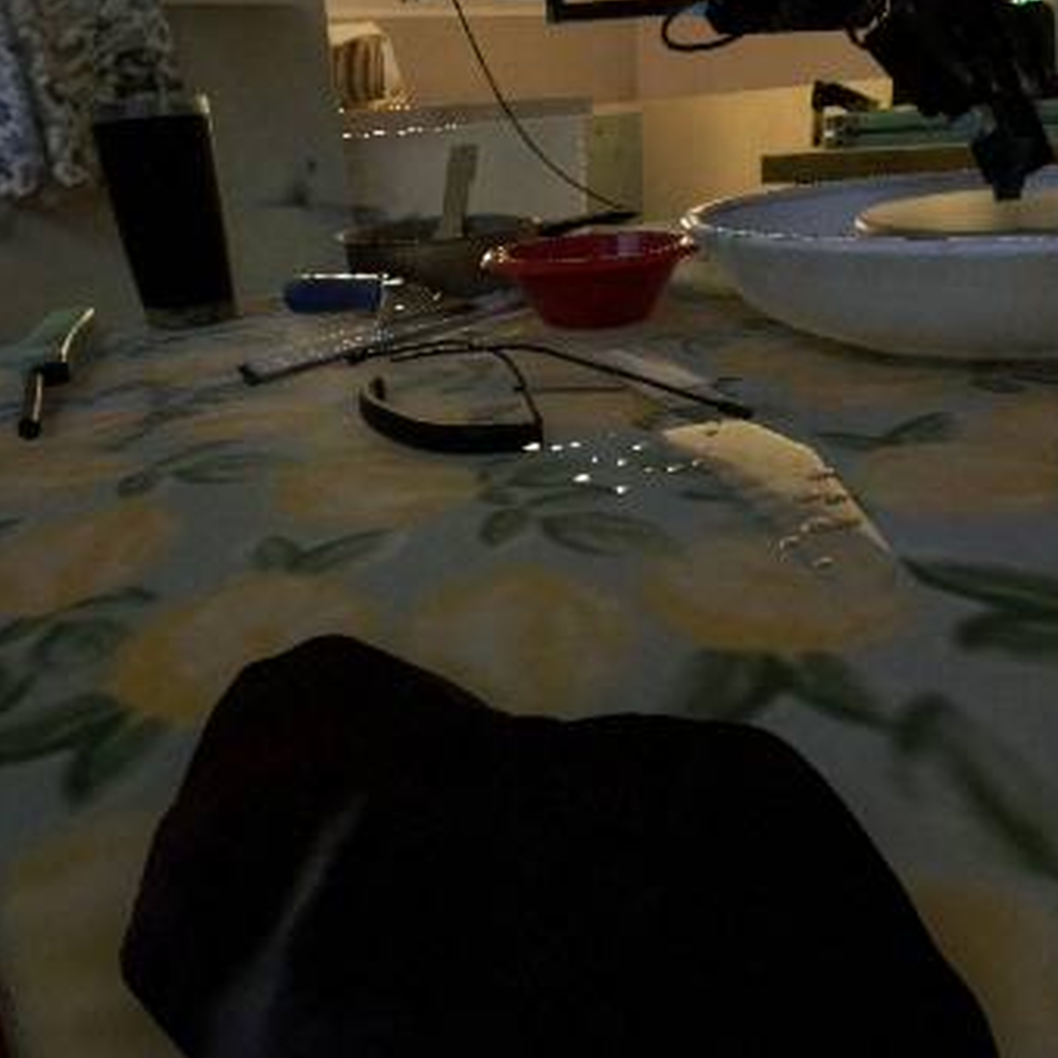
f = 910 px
Prompt: What's the range from the camera to the black tumbler? Give it in meters. Number only.
Response: 0.670

Prompt: What's the end-to-end length of the black tumbler? Give it in meters. Number only.
Response: 0.170

Prompt: How wide do my fingers need to spread to hold the black tumbler? Give it in meters. Number only.
Response: 0.082

